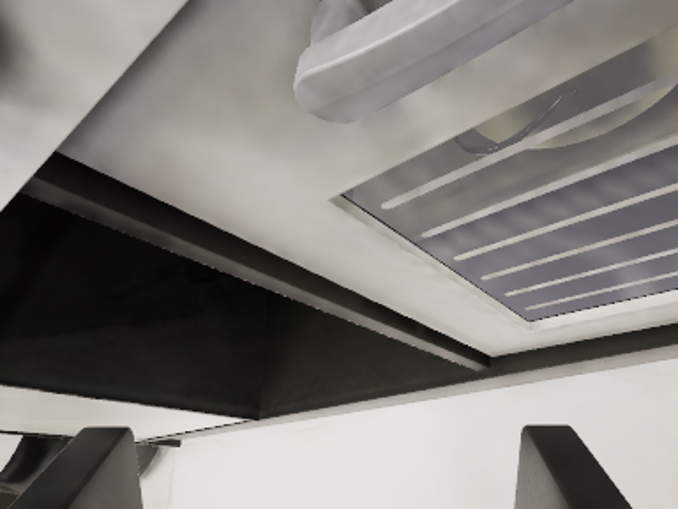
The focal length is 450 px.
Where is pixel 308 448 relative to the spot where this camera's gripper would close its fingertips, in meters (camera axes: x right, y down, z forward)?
(-0.037, 0.210, 0.499)

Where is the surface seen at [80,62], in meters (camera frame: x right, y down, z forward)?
(-0.062, -0.046, 0.111)

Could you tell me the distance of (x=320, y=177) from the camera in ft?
0.53

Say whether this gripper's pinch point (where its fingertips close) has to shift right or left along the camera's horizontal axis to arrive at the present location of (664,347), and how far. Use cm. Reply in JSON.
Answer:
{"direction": "right", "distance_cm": 22.2}

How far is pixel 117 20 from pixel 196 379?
1.474ft

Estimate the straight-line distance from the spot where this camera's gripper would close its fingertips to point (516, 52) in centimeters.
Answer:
10.6

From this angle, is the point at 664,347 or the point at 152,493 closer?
the point at 664,347

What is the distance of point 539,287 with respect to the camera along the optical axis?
26.5cm

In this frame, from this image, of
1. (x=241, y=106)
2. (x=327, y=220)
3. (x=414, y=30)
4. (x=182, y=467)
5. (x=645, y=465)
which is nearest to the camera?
(x=414, y=30)

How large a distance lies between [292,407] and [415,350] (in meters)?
0.17

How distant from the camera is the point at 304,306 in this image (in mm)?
560

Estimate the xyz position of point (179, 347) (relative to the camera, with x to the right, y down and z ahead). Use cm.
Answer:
(-17.2, 10.0, 49.3)

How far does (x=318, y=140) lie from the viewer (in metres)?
0.14

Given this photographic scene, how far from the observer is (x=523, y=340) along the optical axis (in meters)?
0.33

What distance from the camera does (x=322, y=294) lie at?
0.24 meters

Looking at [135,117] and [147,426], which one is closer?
[135,117]

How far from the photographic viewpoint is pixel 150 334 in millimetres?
473

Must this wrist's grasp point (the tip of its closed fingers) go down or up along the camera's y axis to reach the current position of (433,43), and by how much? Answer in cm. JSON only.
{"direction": "up", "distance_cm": 7.3}

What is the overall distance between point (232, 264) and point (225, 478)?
0.57m

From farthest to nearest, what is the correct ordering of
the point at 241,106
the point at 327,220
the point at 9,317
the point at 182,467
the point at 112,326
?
the point at 182,467, the point at 112,326, the point at 9,317, the point at 327,220, the point at 241,106

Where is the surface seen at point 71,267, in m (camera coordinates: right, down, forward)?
(-0.254, 0.013, 0.436)

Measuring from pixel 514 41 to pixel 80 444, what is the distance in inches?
4.87

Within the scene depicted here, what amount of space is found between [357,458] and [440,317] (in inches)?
12.11

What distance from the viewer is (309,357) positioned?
20.56 inches

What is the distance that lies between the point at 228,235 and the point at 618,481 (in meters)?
0.36

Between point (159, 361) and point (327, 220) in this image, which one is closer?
point (327, 220)

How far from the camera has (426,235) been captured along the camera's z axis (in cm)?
21.3
